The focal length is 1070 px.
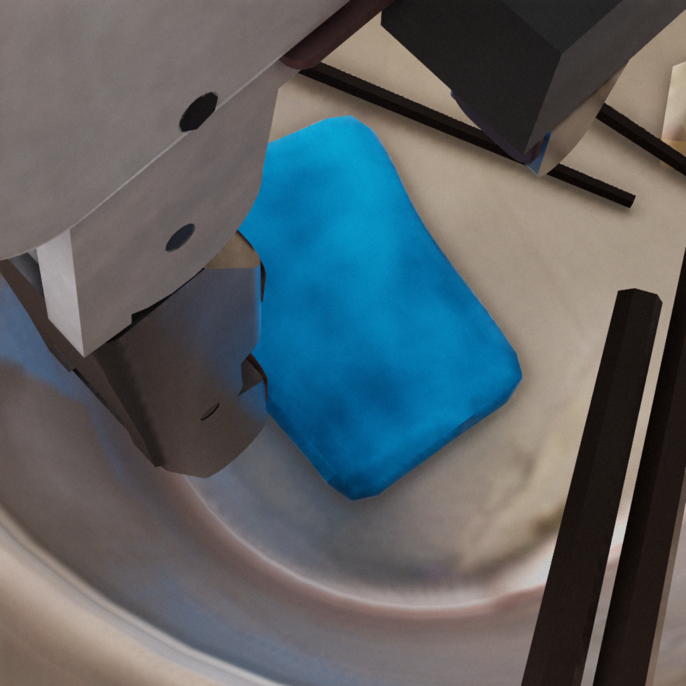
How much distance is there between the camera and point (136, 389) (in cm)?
16.9

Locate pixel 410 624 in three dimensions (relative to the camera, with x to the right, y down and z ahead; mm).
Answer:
(18, 75, 285)

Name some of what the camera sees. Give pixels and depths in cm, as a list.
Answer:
- dark chopstick [461,132]: 34.9 cm

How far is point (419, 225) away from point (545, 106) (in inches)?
8.23

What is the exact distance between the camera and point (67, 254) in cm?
11.9

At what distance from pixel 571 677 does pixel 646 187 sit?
27.0cm

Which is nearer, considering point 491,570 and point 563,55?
point 563,55

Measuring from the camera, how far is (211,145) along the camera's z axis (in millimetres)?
123

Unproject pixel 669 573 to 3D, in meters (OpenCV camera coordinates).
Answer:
(0.033, 0.023, 0.109)

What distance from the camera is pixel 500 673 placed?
0.607ft

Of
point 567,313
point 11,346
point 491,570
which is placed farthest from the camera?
point 567,313

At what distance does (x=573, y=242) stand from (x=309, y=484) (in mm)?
115

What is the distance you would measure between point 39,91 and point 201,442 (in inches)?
5.95

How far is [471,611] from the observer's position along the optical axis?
11.50 inches

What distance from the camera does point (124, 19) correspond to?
8.8 cm

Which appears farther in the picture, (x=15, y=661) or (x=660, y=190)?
(x=660, y=190)

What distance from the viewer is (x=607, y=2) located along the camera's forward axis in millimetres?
106

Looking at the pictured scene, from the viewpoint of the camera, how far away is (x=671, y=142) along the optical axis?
13.69 inches
